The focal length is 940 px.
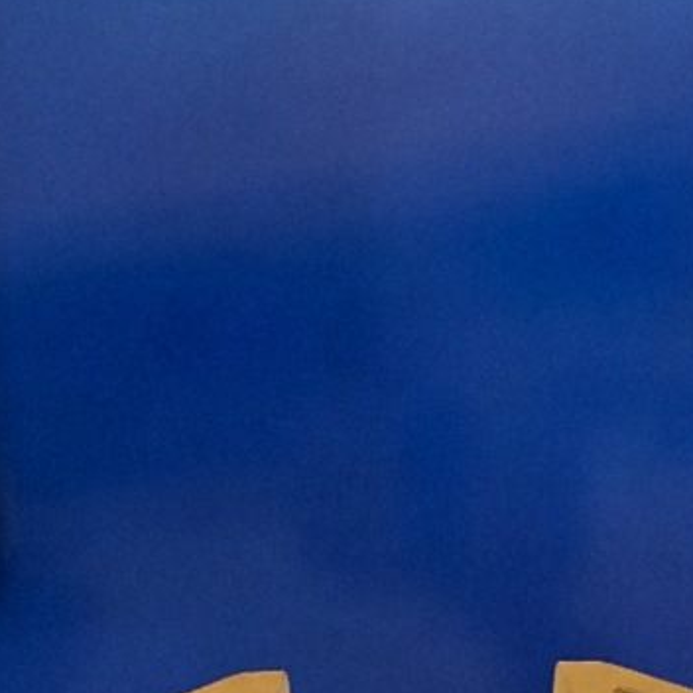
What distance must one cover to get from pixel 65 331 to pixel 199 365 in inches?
0.93

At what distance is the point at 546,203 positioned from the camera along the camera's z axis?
0.158 meters

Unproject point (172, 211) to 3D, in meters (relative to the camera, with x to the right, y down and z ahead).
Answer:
(-0.029, -0.022, 0.164)

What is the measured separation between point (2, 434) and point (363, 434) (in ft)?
0.209

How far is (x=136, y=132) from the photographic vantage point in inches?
6.42

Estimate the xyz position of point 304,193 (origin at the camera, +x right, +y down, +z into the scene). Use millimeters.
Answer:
(-7, -25, 162)

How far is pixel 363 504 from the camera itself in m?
0.165

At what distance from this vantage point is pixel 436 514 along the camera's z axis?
0.164 m

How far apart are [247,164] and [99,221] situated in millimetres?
27

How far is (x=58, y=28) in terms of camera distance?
16.3 cm

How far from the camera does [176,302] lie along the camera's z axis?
0.165m

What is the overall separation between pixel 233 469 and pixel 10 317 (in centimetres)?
4.6

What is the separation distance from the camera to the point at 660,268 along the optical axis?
0.157m

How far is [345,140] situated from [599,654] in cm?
10.0

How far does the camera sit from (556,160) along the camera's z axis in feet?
0.517

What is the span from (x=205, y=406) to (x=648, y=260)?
8.0cm

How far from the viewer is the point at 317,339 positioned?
163 mm

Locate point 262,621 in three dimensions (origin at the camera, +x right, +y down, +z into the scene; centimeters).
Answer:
(-1.5, 5.0, 16.8)
